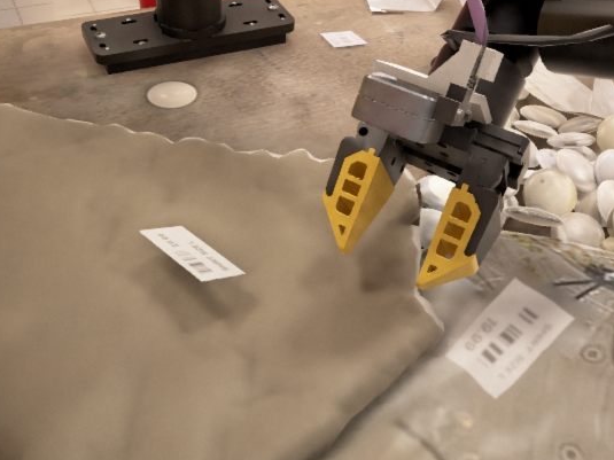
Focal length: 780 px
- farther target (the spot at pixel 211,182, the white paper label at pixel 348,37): The white paper label at pixel 348,37
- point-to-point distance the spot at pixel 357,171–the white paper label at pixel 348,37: 353 mm
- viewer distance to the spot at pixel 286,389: 444 mm
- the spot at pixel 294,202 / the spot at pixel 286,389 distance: 163 mm
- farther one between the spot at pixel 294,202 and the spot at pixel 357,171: The spot at pixel 294,202
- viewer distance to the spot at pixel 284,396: 437 mm
